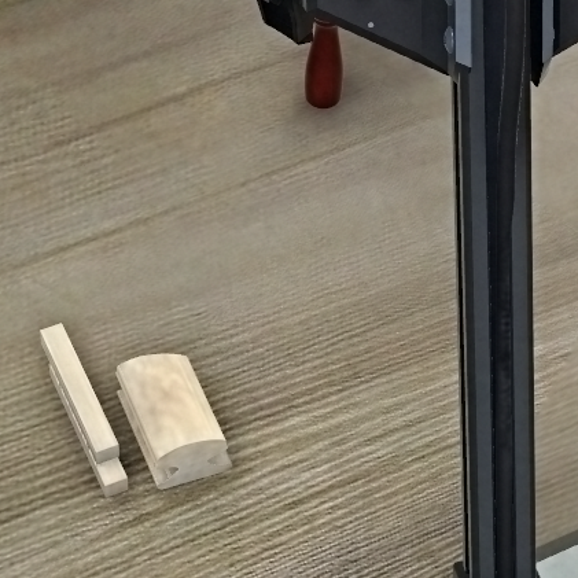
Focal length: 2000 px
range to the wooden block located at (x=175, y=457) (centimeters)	84
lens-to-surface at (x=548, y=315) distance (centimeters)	92
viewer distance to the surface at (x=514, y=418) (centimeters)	59
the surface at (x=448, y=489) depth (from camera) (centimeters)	86
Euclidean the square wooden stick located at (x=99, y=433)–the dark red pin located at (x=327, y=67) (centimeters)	23
